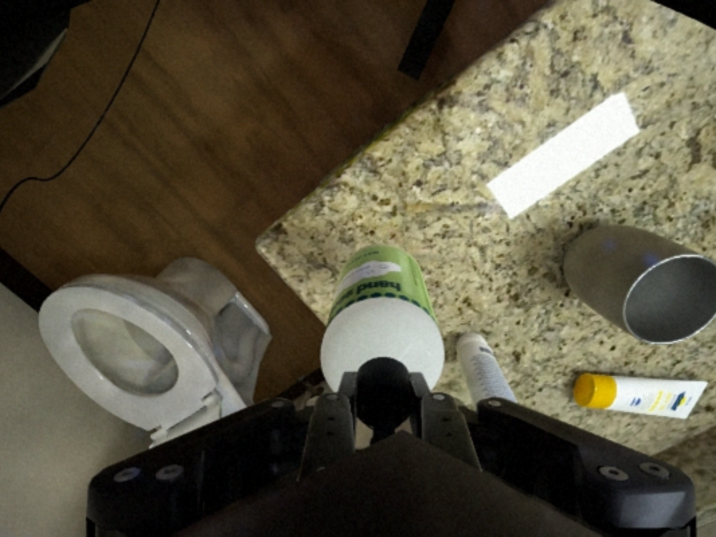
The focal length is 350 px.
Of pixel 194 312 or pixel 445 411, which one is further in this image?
pixel 194 312

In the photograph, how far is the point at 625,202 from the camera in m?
0.343

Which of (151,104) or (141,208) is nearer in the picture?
(151,104)

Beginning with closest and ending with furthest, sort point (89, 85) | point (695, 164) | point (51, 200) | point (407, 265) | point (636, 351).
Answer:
point (407, 265) → point (695, 164) → point (636, 351) → point (89, 85) → point (51, 200)

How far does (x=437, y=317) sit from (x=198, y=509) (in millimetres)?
345

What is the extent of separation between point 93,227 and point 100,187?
0.150 meters

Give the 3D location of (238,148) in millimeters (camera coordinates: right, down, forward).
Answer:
(-377, -383, 1147)

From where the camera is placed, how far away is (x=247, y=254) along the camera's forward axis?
1.277 m

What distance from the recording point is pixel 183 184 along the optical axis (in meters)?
1.199

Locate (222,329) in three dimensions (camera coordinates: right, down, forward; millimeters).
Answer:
(-447, 203, 1201)

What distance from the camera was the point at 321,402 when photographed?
0.123 meters

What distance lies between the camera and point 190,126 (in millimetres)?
1132

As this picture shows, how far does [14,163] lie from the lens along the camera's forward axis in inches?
47.37

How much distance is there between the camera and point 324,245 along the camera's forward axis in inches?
14.81

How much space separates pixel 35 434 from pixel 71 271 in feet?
1.778

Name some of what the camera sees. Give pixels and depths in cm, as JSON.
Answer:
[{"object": "white tube", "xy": [658, 392], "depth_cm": 40.2}, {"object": "green soap pump bottle", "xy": [370, 282], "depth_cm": 20.5}, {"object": "toilet seat", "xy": [57, 310], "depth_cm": 90.2}, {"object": "grey cup", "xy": [626, 274], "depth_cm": 26.8}]

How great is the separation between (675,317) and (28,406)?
154.5 centimetres

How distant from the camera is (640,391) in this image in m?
0.398
